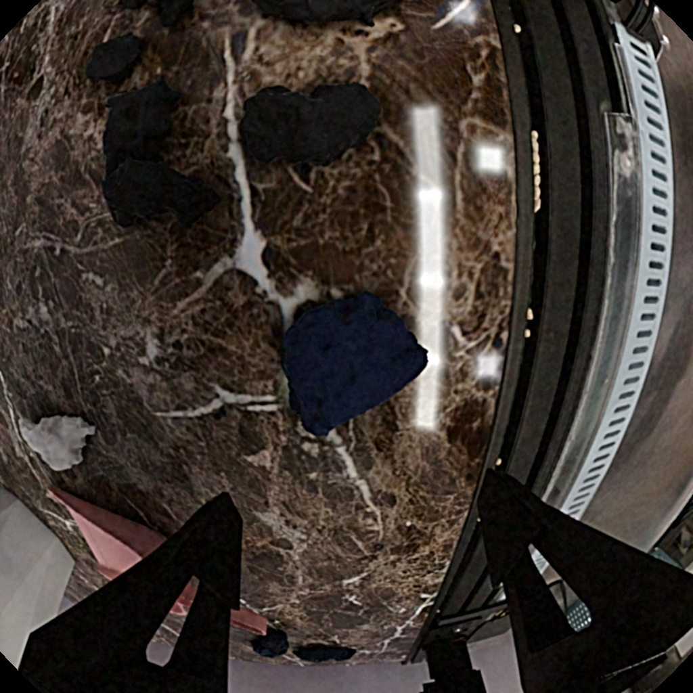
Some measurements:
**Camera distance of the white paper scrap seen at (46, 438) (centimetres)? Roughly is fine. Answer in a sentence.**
The white paper scrap seen at (46, 438) appears at a camera distance of 13 cm.

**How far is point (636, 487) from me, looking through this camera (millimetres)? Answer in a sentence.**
In camera coordinates, point (636, 487) has a depth of 204 mm.

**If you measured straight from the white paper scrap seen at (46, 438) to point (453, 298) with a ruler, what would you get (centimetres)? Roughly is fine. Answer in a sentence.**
The real-world distance between the white paper scrap seen at (46, 438) and point (453, 298) is approximately 25 cm.

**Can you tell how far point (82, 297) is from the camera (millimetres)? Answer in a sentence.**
From where the picture was taken, point (82, 297) is about 120 mm away.

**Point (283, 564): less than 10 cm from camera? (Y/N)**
N.

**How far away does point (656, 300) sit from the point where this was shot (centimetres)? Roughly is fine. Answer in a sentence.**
From where the picture was taken, point (656, 300) is about 13 cm away.

